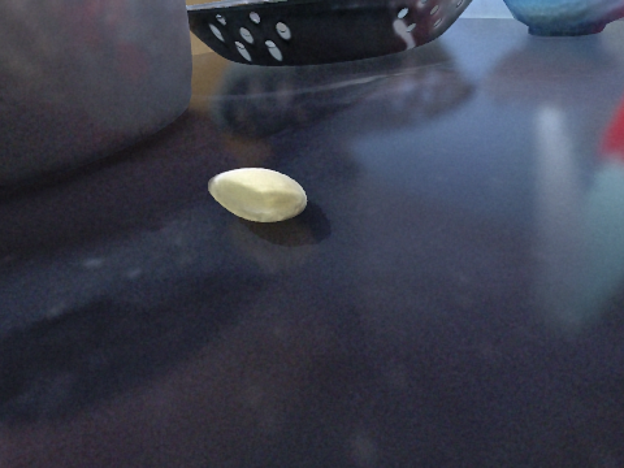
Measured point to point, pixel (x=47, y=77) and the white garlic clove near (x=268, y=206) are 9.6 centimetres apart.
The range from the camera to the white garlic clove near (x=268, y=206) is 7.1 centimetres.
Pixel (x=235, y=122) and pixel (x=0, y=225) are 10.0 centimetres apart.
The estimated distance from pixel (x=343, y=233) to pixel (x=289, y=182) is 2.0 centimetres.
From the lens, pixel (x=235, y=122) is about 15.6 centimetres away.
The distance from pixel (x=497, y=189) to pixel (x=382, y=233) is 3.9 centimetres.
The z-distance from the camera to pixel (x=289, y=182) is 7.9 centimetres.
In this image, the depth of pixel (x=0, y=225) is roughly 10.5 centimetres.
